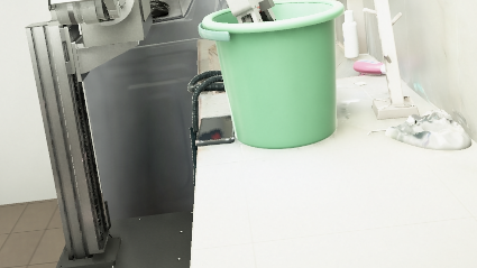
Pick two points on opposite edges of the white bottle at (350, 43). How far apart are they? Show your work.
Real span ≈ 11.7 cm
Edge pixels: (349, 22), (352, 58)
Span in the image = √((352 − 349)² + (58 − 22)²) = 36 px
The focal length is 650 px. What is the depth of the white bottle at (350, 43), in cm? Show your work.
Depth = focal length × real span ÷ span in the image = 650 × 11.7 ÷ 36 = 211.2 cm
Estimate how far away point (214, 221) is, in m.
1.10
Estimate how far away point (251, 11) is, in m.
1.38
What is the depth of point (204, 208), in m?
1.16
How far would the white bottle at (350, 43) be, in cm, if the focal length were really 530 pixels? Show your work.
Depth = focal length × real span ÷ span in the image = 530 × 11.7 ÷ 36 = 172.2 cm
